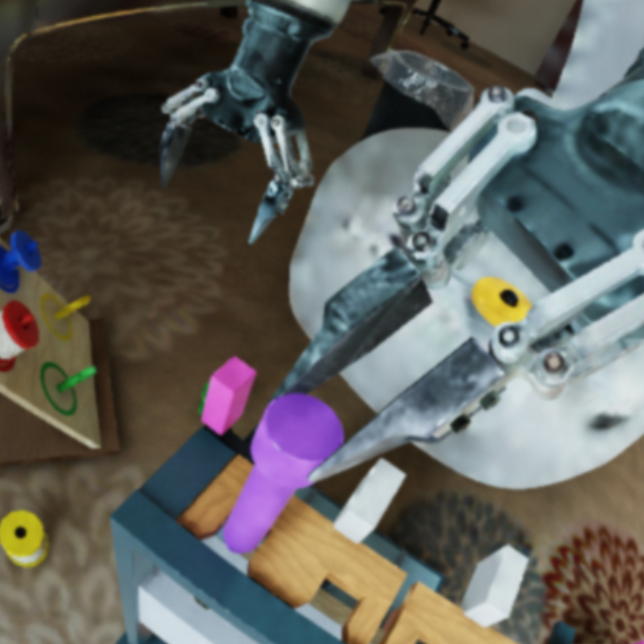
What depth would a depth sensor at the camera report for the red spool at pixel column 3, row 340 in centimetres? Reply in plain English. The distance between the camera and the red spool at pixel column 3, row 340 comes out to 39.7 centimetres.
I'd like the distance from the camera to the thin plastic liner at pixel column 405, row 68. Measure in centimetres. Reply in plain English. The depth of the thin plastic liner at pixel column 405, row 68 is 107.9 centimetres.
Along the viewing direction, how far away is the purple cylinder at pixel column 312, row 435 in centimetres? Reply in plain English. The purple cylinder at pixel column 312, row 435 sits 14.4 centimetres from the camera.
